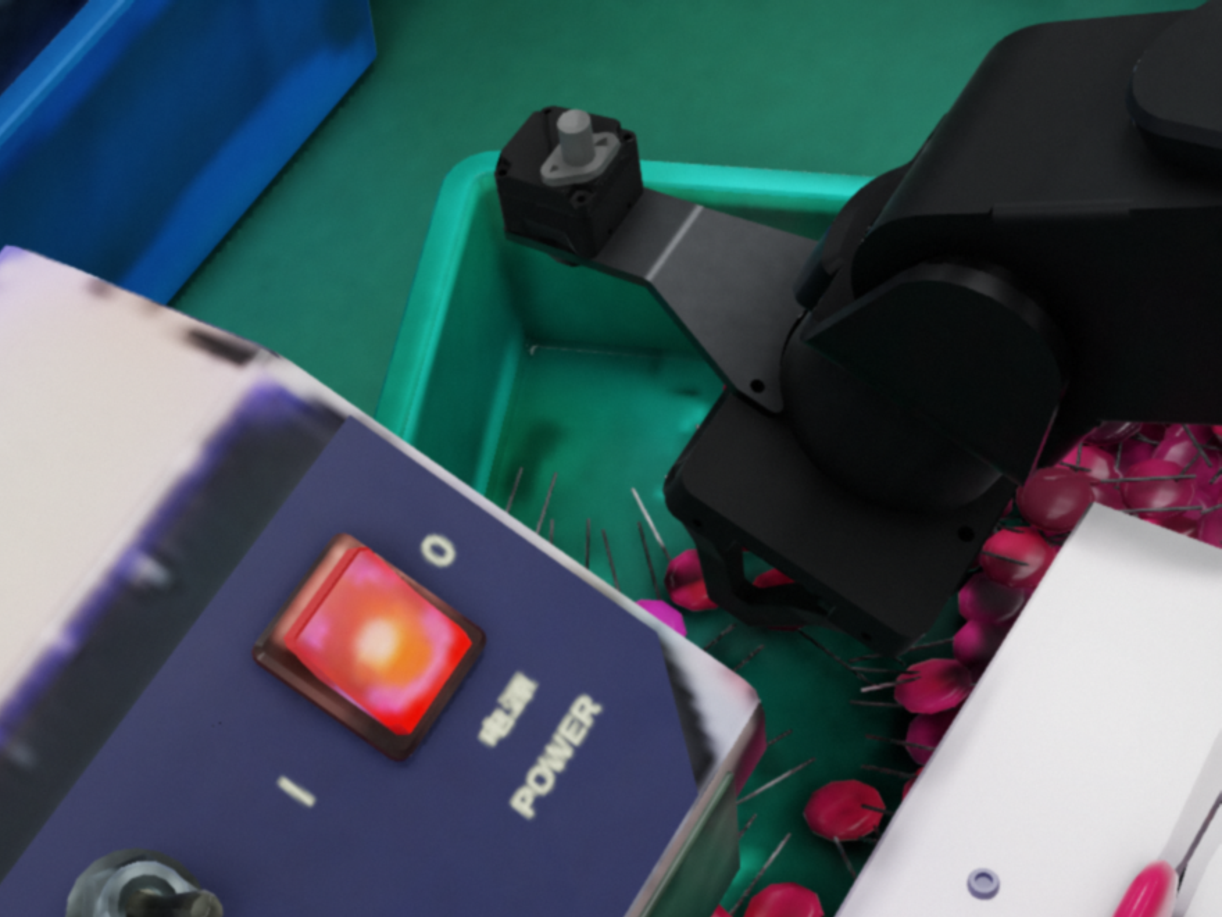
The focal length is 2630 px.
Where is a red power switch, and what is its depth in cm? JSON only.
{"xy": [347, 634], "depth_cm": 35.4}
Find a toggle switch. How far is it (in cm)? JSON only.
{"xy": [145, 906], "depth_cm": 33.0}
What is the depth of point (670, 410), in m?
0.741
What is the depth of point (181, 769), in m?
0.348
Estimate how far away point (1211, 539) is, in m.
0.675
